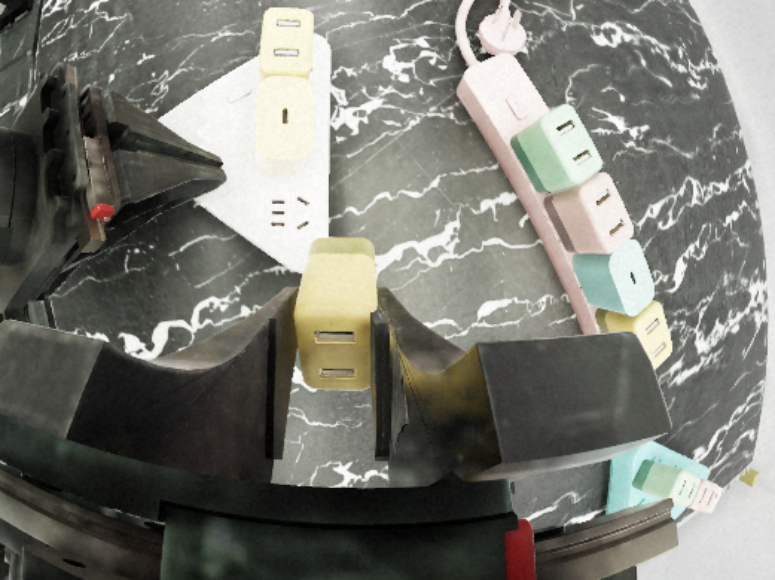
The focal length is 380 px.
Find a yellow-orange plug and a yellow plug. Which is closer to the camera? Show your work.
Yellow-orange plug: pixel (277, 109), depth: about 17.1 cm
Yellow plug: pixel (336, 362), depth: about 12.4 cm
Compare the depths: 12.4 < 17.1
Answer: yellow plug
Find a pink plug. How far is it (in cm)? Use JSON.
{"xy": [576, 208], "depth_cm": 18.4}
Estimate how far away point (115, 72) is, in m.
0.25
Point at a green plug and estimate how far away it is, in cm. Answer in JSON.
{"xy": [548, 167], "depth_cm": 19.1}
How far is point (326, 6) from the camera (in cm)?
25.0
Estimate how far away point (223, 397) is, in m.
0.07
